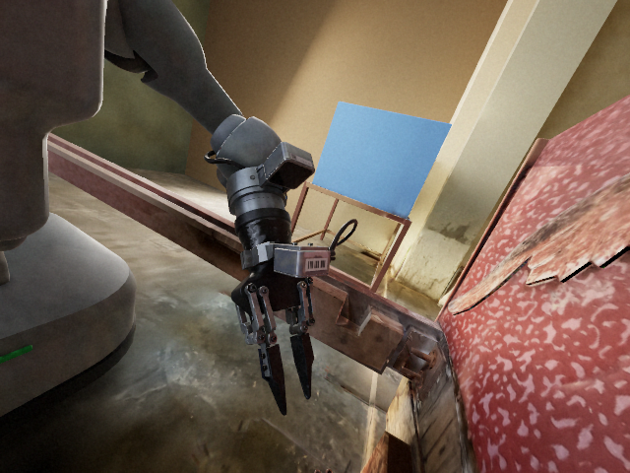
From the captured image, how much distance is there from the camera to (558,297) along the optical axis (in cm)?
18.0

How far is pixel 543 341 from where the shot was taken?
173 millimetres

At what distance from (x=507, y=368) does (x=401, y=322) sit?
166 millimetres

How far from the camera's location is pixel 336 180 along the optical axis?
3.978 ft

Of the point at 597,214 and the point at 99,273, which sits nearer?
the point at 597,214

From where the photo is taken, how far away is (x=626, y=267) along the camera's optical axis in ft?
0.474

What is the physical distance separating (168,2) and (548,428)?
61.9 cm

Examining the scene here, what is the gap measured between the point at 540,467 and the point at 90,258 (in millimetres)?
755

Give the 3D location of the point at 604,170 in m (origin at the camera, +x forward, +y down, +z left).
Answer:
(0.186, -0.059, -0.259)

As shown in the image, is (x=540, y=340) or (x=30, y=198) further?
(x=30, y=198)

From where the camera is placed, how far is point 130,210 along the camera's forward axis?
536mm

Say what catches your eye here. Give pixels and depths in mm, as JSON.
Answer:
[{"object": "long reddish-brown beam", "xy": [196, 237], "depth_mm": 475}]

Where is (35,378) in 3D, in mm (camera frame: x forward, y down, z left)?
(357, 243, 477)

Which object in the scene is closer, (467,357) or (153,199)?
(467,357)

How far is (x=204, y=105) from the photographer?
16.13 inches

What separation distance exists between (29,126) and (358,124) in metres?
1.149

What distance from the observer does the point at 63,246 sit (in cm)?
48.7

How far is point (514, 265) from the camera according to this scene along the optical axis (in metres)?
0.237
